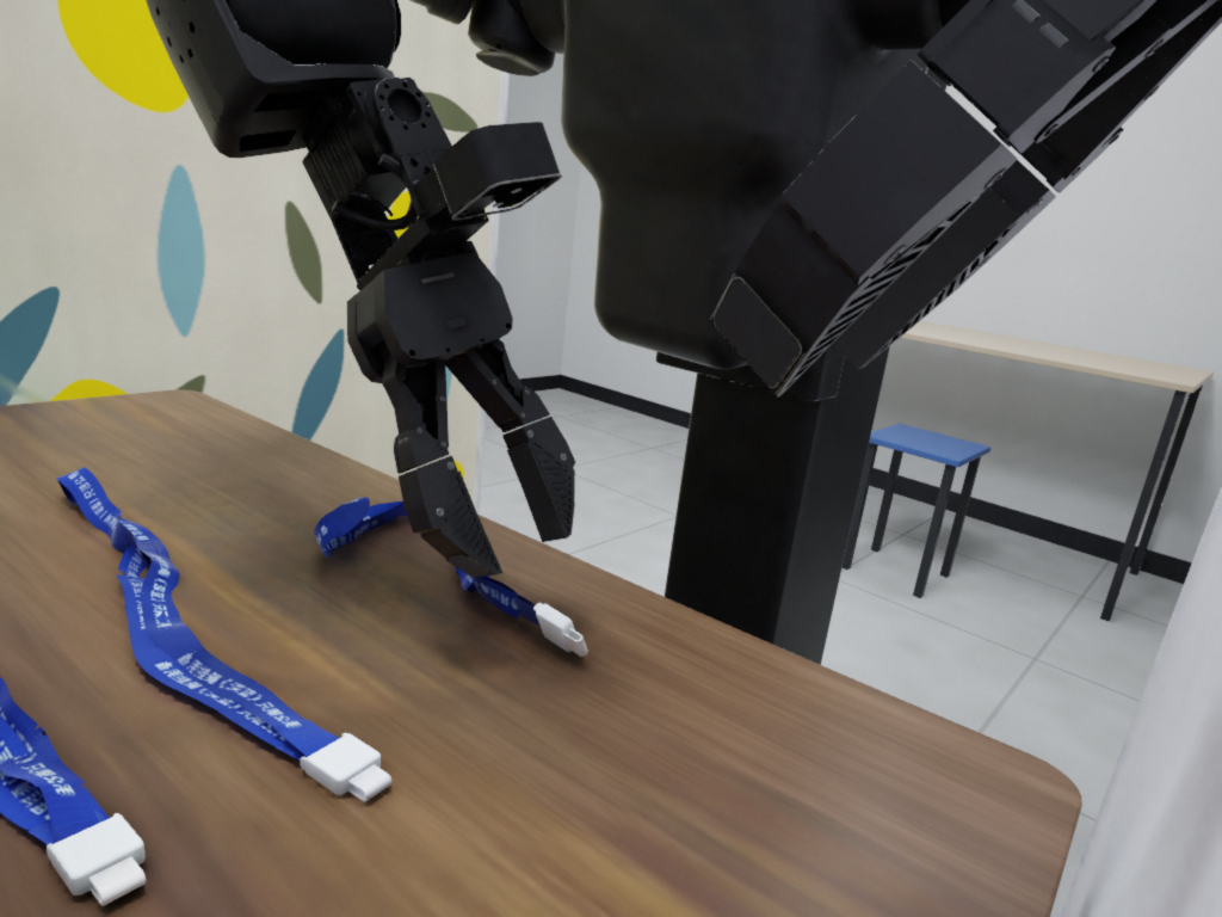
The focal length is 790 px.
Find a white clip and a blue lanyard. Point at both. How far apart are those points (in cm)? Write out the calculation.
White clip: pixel (549, 621), depth ~ 48.5 cm
Blue lanyard: pixel (150, 602), depth ~ 48.9 cm
Difference across the image ~ 24.8 cm
Depth difference = 48.9 - 48.5 = 0.4 cm
Total distance = sqrt(difference across the image**2 + depth difference**2) = sqrt(24.8**2 + 0.4**2) = 24.8 cm
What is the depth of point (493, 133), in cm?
37.4
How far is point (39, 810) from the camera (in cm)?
32.6
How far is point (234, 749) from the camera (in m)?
0.379
